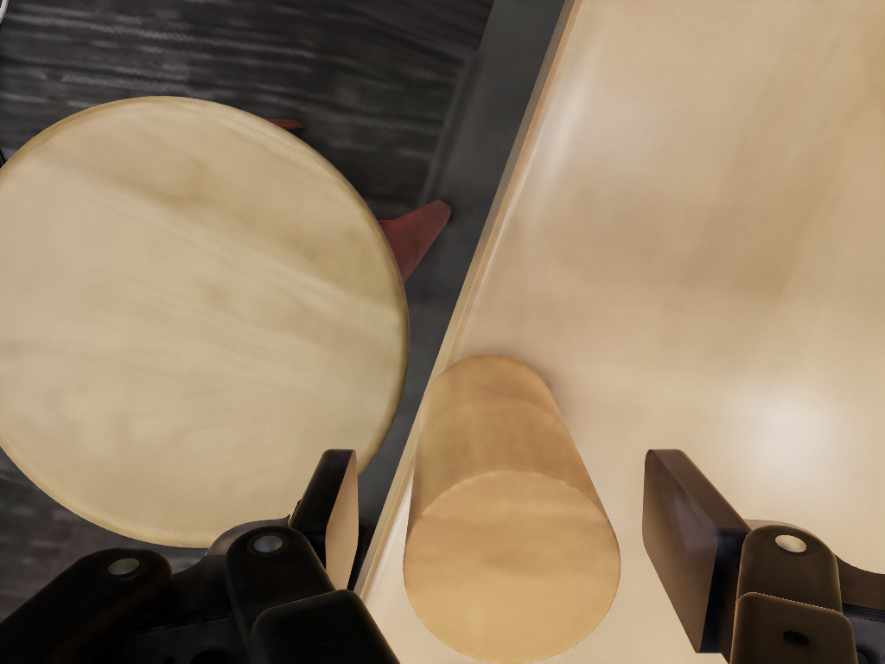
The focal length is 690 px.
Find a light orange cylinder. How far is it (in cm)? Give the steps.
Location: (488, 443)
Edges: (403, 554), (588, 472)
Span in pixels = sqrt((588 - 403)^2 + (554 - 472)^2) = 202 px
True span: about 3.7 cm
Distance = focal length * true span / span in pixels = 690 * 3.7 / 202 = 12.6 cm
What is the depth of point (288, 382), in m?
0.512
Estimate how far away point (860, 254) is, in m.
0.185
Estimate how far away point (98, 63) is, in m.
1.108
